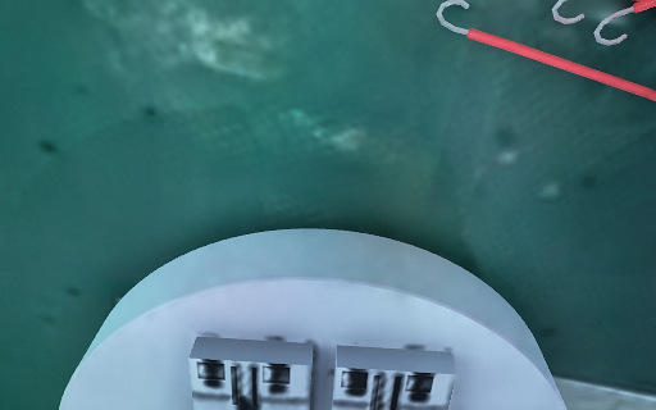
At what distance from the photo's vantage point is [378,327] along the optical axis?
84 mm

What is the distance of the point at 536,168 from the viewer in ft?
0.30

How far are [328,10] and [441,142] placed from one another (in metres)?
0.03

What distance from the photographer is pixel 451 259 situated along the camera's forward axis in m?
0.10

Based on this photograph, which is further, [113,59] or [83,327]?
[83,327]

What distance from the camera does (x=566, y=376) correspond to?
11.6 cm

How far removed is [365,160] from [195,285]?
0.121ft

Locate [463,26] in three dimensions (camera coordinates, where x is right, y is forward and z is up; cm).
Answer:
(2.1, 7.9, 2.8)

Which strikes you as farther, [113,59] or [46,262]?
[46,262]

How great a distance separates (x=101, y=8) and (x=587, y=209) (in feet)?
0.30

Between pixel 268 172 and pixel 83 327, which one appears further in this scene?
pixel 83 327

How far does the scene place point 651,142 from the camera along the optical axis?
87 millimetres

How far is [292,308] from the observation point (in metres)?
0.08

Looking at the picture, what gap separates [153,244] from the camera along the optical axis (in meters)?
0.10

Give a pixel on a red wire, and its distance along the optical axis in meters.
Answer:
[586, 73], 0.080 meters

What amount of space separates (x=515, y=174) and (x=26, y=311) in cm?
11.2

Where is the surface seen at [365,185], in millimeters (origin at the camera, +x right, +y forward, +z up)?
(7, 95, 4)

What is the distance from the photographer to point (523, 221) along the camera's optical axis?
96 millimetres
